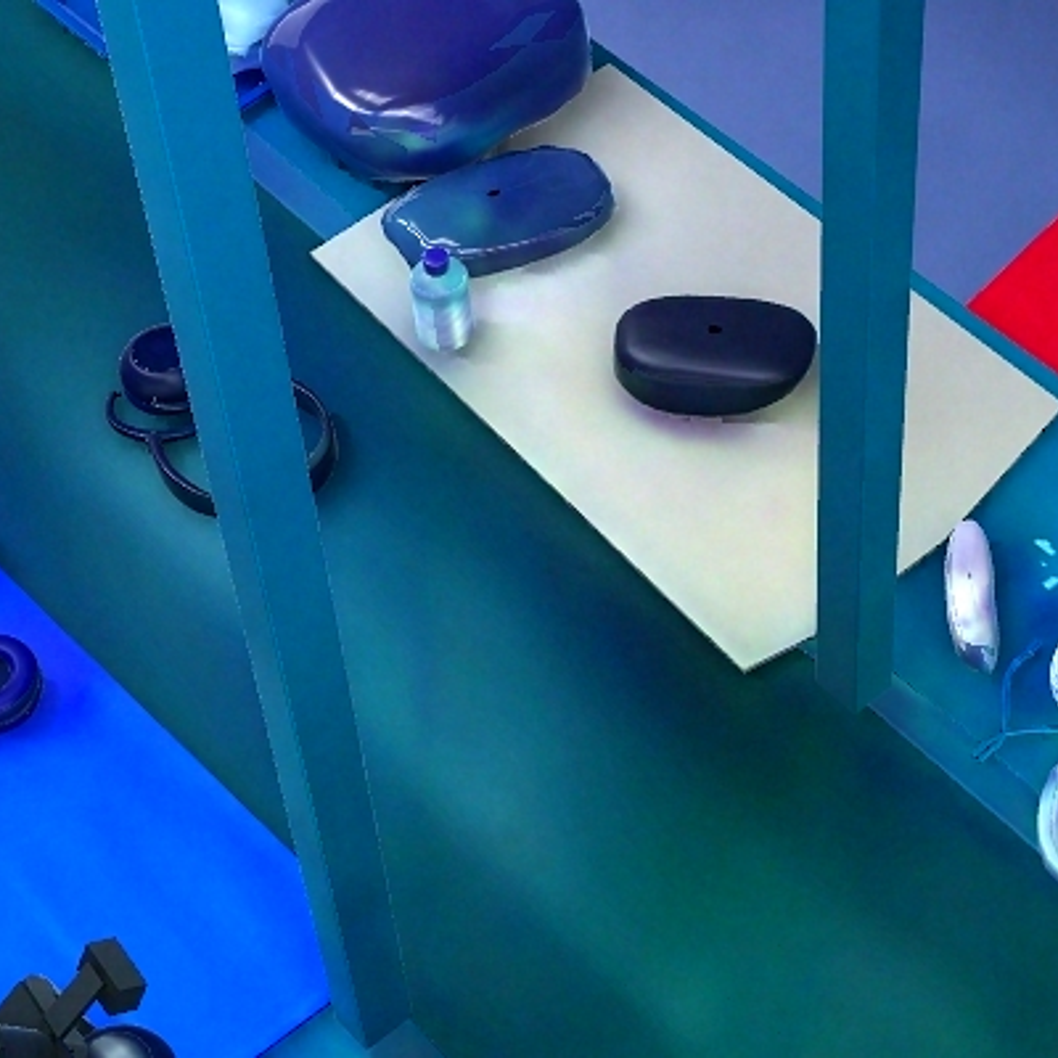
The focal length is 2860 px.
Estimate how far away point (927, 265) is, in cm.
336.0
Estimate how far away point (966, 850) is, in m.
2.02
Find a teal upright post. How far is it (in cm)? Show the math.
Pixel: (871, 469)
Edges: (820, 356), (906, 357)
Apparent size = sqrt((906 - 820)^2 + (357 - 356)^2) = 86 px
Physical size ≈ 5.4 cm
Depth = focal length * physical size / apparent size = 2860 * 5.4 / 86 = 179.6 cm
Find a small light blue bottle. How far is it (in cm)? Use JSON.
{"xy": [440, 289], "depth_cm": 231.2}
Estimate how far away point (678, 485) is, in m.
2.24
